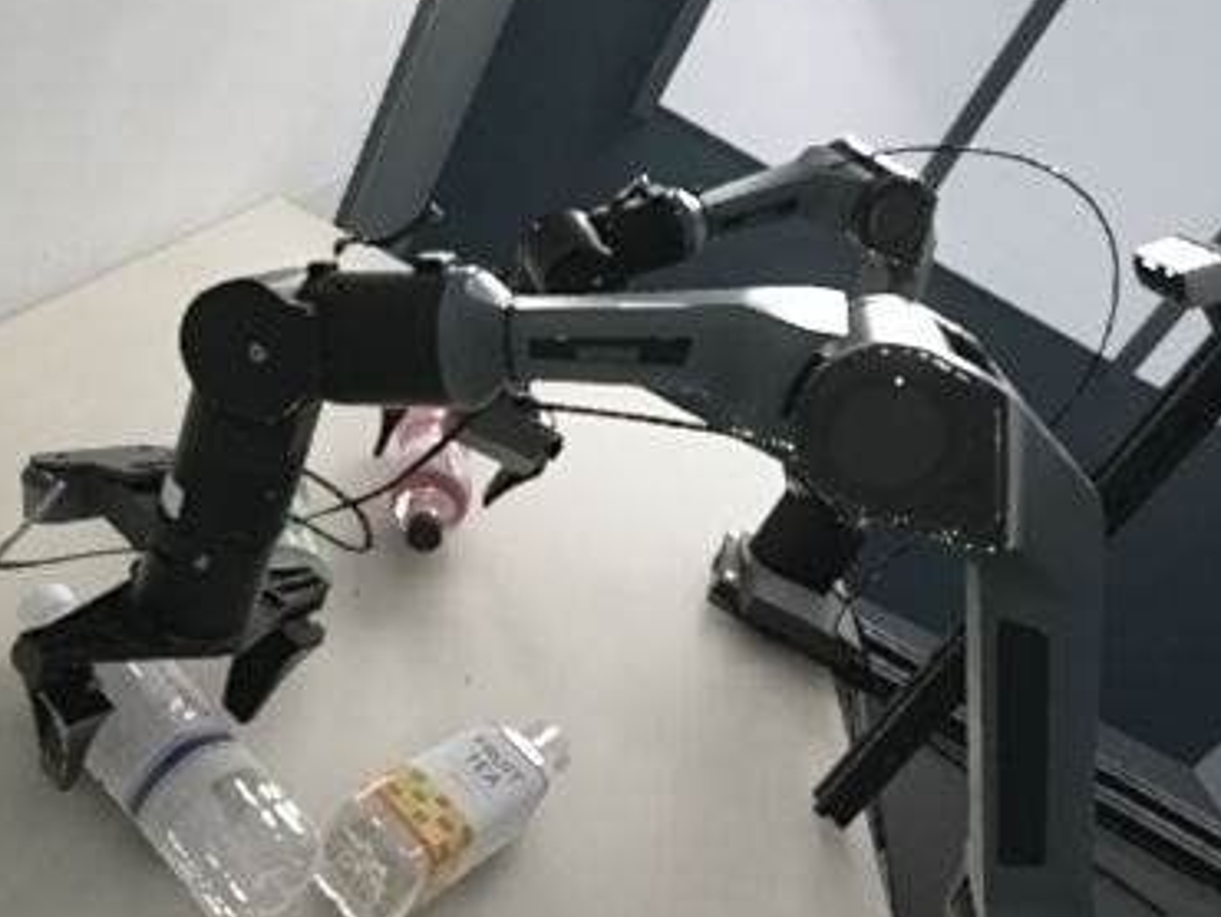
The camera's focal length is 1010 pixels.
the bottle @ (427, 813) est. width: 7 cm
